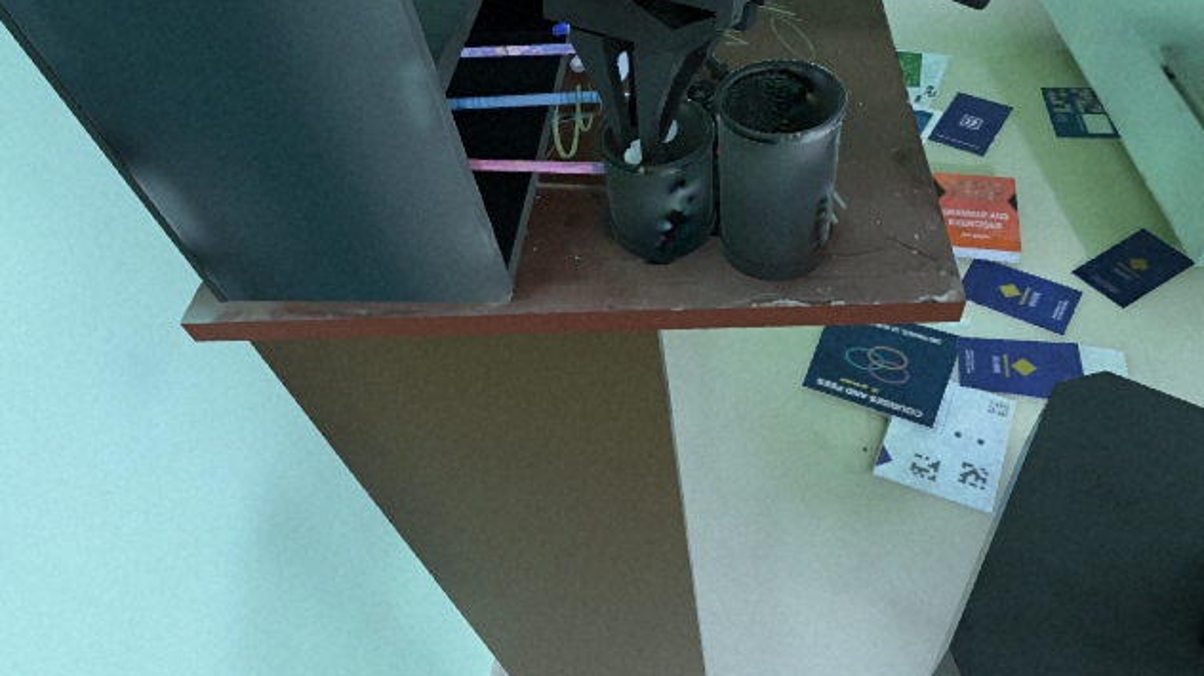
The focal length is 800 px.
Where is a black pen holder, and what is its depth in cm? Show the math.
Pixel: (749, 200)
Endpoints: (598, 148), (836, 176)
Size in the image = √((836 − 598)² + (176 − 148)²) = 240 px
Actual size ≈ 12.3 cm
Distance from the camera = focal length × actual size ÷ size in the image = 800 × 12.3 ÷ 240 = 41.0 cm
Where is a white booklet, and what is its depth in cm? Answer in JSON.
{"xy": [982, 433], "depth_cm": 152.4}
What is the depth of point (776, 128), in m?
0.437
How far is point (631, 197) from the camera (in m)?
0.428
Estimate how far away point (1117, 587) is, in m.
1.080
